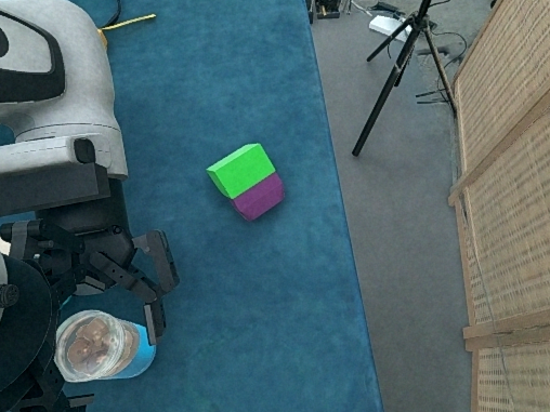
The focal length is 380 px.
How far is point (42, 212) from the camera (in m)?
0.327
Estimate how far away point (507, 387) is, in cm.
90.3
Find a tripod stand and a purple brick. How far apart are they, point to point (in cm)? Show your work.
Tripod stand: at (418, 16), depth ≈ 108.7 cm
Purple brick: at (252, 204), depth ≈ 44.8 cm
Difference across the image ≈ 63.4 cm
Depth difference = 108.7 − 44.8 = 63.9 cm
Straight-line distance = √(difference across the image² + depth difference²) = √(63.4² + 63.9²) = 90.0 cm
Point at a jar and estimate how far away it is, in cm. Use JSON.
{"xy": [131, 362], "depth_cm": 34.3}
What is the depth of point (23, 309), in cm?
18.2
